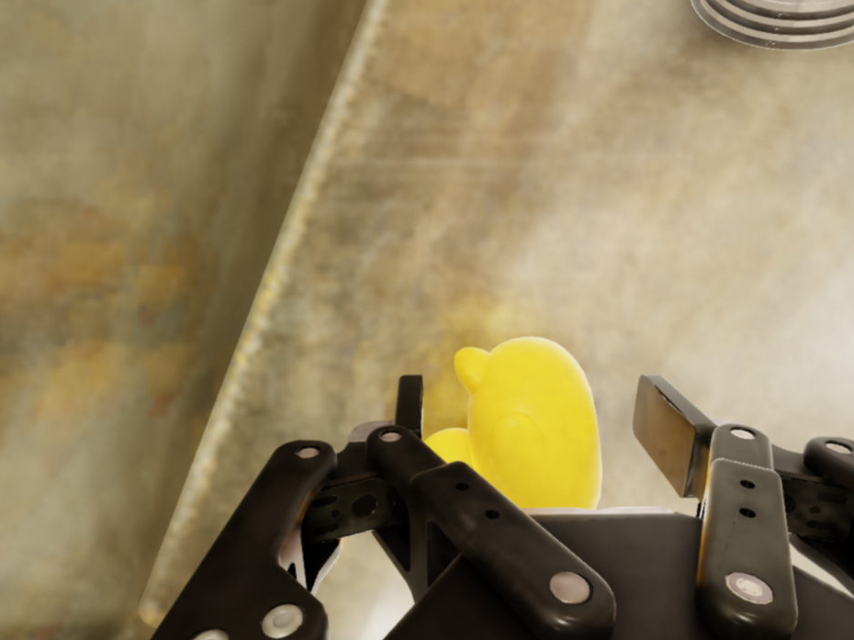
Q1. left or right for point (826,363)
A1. right

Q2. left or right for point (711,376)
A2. right

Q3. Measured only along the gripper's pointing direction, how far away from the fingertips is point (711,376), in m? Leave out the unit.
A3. 0.023

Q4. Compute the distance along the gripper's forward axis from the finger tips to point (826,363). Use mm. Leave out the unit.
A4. 24

